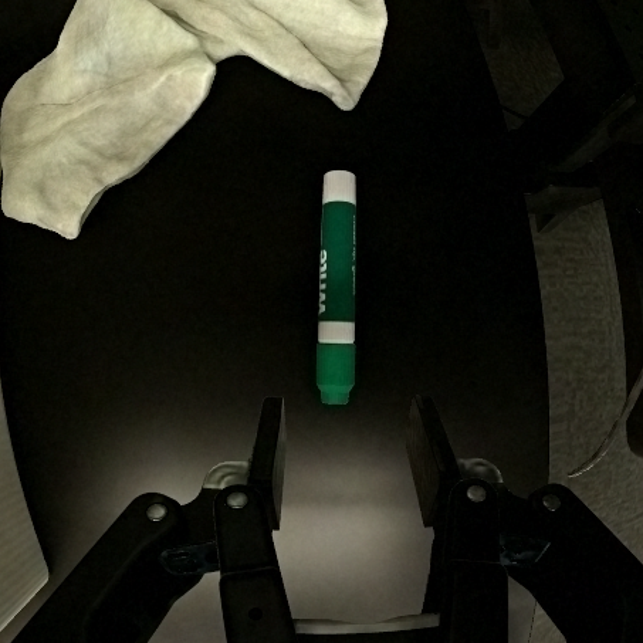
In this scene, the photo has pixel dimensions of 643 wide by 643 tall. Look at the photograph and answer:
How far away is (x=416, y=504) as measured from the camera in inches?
8.39

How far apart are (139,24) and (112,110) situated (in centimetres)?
5.9

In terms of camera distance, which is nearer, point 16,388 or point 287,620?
point 287,620

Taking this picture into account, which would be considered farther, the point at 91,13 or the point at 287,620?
the point at 91,13

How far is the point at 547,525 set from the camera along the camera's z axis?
71 mm

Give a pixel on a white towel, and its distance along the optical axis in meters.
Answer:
(148,34), 0.186 meters

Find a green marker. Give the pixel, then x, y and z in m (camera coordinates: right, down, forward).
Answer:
[342, 304], at (0.011, -0.009, 0.199)

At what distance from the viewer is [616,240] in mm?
179

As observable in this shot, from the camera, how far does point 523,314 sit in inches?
8.62

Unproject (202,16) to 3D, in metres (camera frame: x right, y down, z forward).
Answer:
(-0.081, -0.204, 0.202)

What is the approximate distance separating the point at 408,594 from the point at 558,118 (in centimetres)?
46.7

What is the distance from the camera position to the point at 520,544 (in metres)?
0.076

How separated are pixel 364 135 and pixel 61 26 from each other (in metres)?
0.299

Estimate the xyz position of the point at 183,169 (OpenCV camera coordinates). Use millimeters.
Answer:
(-85, -93, 222)

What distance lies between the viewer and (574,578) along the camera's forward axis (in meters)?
0.071

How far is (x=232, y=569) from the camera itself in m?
0.065

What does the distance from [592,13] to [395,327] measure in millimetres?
269

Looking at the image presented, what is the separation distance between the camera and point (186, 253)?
0.219 meters
